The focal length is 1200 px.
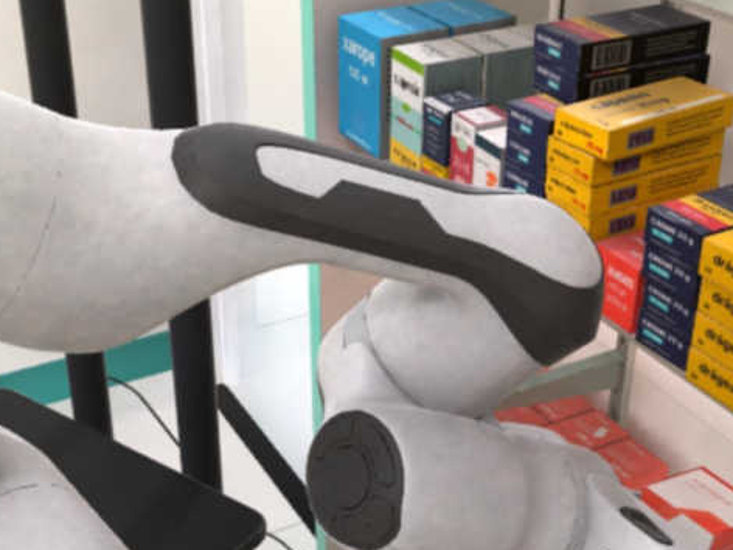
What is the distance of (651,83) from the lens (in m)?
0.929

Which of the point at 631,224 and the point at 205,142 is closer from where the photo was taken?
the point at 205,142

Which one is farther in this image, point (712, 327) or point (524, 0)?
point (524, 0)

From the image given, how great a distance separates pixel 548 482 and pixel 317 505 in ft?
0.422

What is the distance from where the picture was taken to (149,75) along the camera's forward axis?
3.993 feet

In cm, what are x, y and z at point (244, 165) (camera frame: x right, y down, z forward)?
(-5.6, -5.0, 54.7)

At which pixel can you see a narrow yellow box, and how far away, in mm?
(606, 121), 846 mm

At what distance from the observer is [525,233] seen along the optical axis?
61.9 cm

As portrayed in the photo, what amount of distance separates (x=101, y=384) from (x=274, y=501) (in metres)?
0.978

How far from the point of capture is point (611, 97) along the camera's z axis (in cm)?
89.0

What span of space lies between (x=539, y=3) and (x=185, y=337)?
0.538 meters

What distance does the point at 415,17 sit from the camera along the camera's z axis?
1.143 meters

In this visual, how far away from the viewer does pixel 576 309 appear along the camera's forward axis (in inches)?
24.50

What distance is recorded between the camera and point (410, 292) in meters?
0.649

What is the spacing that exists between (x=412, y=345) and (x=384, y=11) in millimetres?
592

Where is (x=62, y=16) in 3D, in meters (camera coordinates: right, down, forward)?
(-0.338, -0.288, 1.330)

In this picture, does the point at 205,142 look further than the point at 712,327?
No

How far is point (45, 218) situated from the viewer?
20.06 inches
